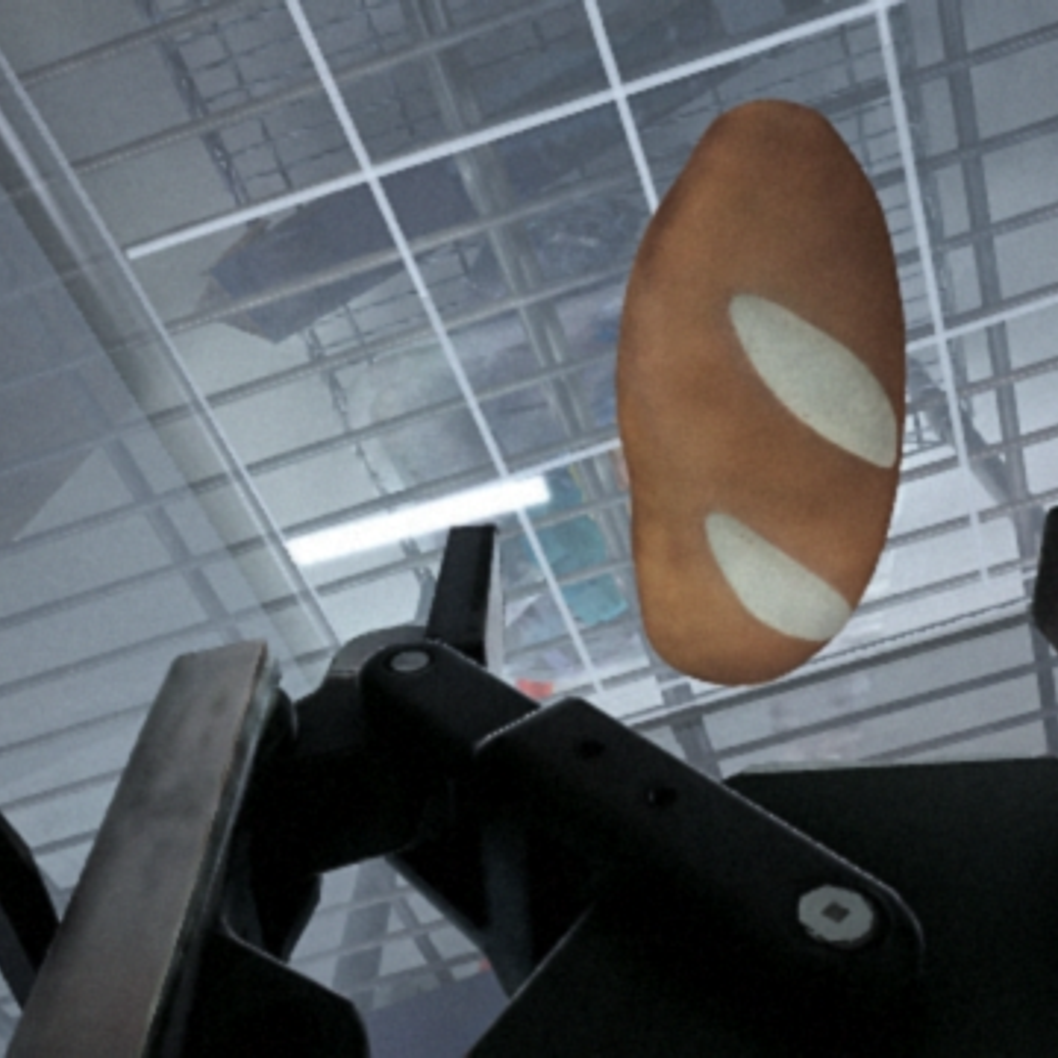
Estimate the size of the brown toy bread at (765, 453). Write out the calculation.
Physical size ≈ 12.9 cm
Edges: (745, 100), (779, 681)
Size in the image = √((779 - 745)² + (681 - 100)²) = 582 px
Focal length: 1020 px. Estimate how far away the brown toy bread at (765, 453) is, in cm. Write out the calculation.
Distance = focal length × physical size / size in the image = 1020 × 12.9 / 582 = 22.6 cm
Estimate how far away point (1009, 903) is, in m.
0.08
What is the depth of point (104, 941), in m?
0.07
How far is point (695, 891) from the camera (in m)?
0.08
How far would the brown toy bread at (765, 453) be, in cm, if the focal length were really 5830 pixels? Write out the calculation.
Distance = focal length × physical size / size in the image = 5830 × 12.9 / 582 = 129.2 cm
